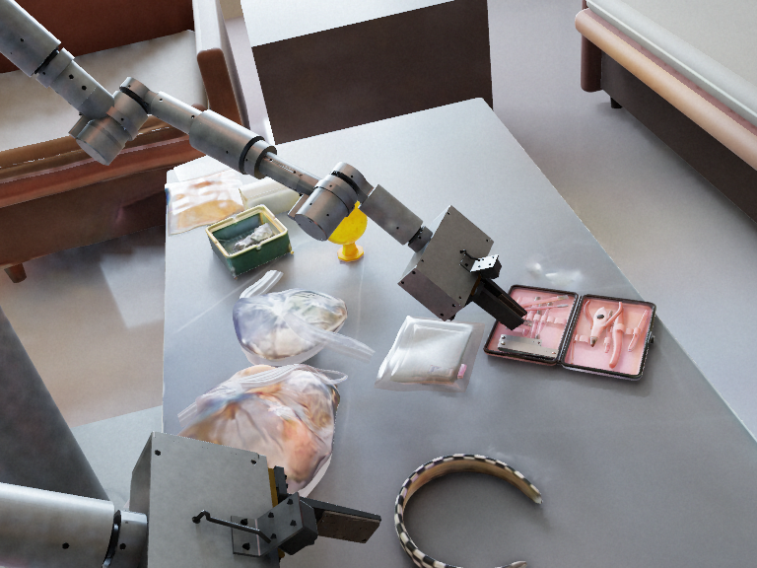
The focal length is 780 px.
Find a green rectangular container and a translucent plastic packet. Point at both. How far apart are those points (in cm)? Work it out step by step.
Green rectangular container: at (272, 249), depth ≈ 132.3 cm
Translucent plastic packet: at (423, 361), depth ≈ 107.2 cm
Difference in the image plane ≈ 28.1 cm
Depth difference = 132.3 - 107.2 = 25.1 cm
Straight-line distance = √(difference in the image plane² + depth difference²) = √(28.1² + 25.1²) = 37.7 cm
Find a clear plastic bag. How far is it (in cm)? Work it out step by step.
Pixel: (271, 320)
Edges: (232, 319), (346, 316)
Size in the image = √((346 - 232)² + (319 - 316)²) = 114 px
Real size ≈ 16.9 cm
Distance = focal length · real size / size in the image = 780 · 16.9 / 114 = 115.6 cm
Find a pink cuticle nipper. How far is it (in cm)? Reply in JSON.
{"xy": [596, 331], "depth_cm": 106.1}
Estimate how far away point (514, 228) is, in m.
1.30
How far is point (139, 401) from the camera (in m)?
1.78
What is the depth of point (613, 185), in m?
2.15
